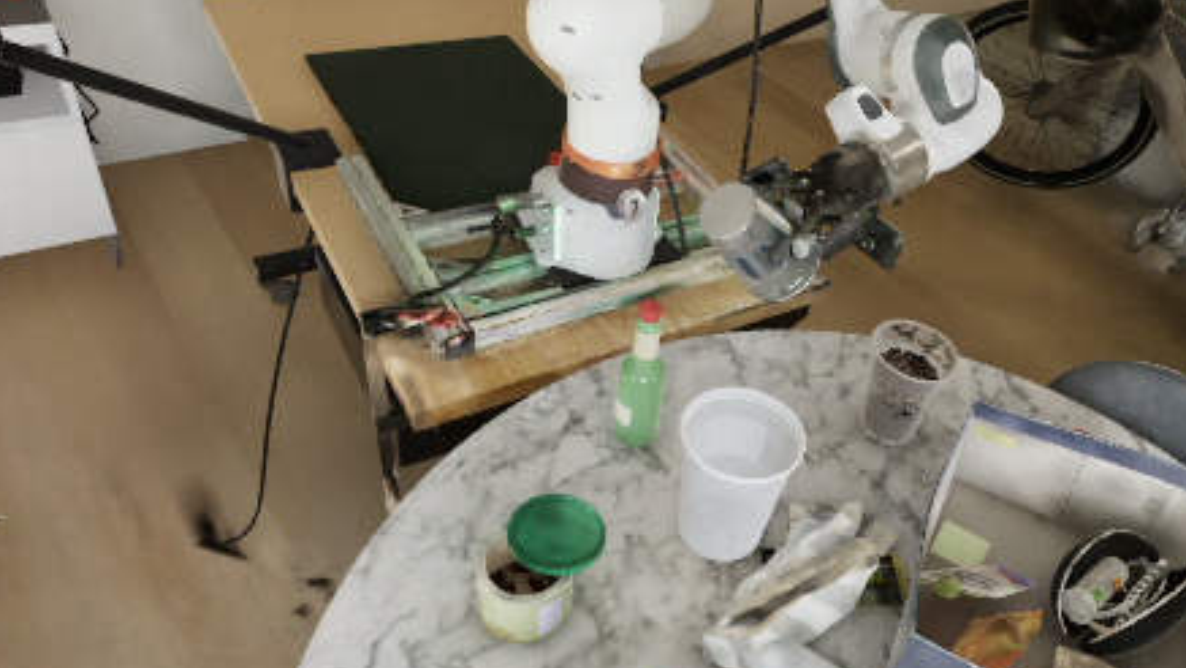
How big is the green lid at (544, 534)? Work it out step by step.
Actual size ≈ 8.3 cm
Edges: (507, 534), (604, 534)
Apparent size = 604 - 507 = 97 px
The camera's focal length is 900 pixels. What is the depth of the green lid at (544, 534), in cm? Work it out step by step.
Distance = focal length × actual size / apparent size = 900 × 8.3 / 97 = 77.0 cm
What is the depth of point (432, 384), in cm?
102.7
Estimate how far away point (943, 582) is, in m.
0.780
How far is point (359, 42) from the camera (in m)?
1.632
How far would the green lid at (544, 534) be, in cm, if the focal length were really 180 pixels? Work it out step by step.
Distance = focal length × actual size / apparent size = 180 × 8.3 / 97 = 15.4 cm
